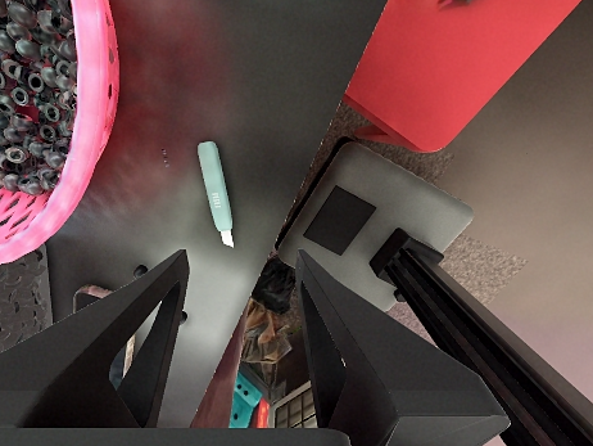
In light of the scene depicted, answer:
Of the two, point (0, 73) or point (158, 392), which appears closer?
point (158, 392)

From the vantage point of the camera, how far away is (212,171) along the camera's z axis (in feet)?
0.67

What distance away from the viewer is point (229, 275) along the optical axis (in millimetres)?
259

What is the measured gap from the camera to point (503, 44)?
43.6 cm

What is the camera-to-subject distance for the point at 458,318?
0.54 m

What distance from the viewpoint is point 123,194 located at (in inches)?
8.60

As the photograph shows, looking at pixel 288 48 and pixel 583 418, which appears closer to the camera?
pixel 288 48

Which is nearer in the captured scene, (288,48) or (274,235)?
(288,48)

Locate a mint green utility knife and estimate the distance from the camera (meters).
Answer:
(221,202), 0.216 meters

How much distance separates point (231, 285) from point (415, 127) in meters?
0.42

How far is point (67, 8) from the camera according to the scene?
10.4cm

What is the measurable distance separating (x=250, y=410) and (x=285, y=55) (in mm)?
1335

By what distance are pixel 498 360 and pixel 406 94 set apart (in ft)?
1.48

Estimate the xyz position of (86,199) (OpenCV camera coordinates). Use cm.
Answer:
(-22.3, -2.5, 21.7)

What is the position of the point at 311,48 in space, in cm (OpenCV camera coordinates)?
(0.7, -13.7, 18.9)

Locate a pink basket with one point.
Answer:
(99, 67)

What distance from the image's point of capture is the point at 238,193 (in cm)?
22.7

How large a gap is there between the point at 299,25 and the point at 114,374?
44.0 cm

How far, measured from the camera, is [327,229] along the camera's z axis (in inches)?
32.87
